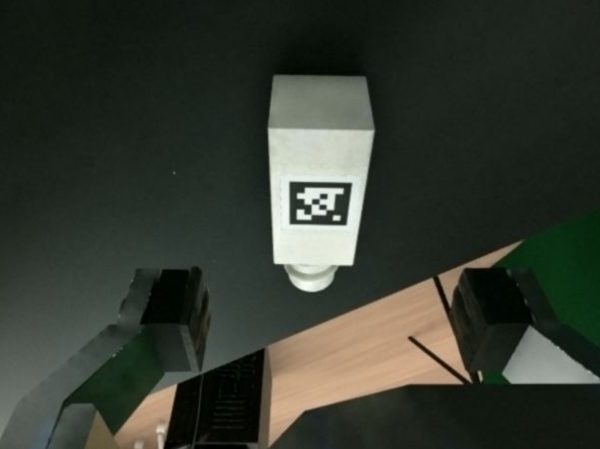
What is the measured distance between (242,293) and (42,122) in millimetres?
123

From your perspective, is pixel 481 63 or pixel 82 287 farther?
pixel 82 287

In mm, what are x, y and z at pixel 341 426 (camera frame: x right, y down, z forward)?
(2, 10, 22)

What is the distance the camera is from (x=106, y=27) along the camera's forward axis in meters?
0.137

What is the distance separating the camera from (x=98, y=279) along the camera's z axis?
23.2 centimetres

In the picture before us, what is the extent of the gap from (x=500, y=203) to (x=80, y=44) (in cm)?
16.5

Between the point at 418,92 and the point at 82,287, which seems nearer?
the point at 418,92

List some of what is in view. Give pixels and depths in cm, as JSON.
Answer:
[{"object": "white table leg", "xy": [319, 171], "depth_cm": 13.8}]

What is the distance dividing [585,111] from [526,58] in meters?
0.033

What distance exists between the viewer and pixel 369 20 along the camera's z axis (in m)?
0.134

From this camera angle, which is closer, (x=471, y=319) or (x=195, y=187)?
(x=471, y=319)

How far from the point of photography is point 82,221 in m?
0.200

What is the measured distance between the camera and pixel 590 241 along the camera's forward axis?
1.065 m

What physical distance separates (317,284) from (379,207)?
42 mm

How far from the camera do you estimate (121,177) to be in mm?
181

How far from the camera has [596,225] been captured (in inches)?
41.99

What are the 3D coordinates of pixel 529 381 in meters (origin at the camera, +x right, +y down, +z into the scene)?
(0.048, 0.033, 0.094)

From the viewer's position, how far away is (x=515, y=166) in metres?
0.174
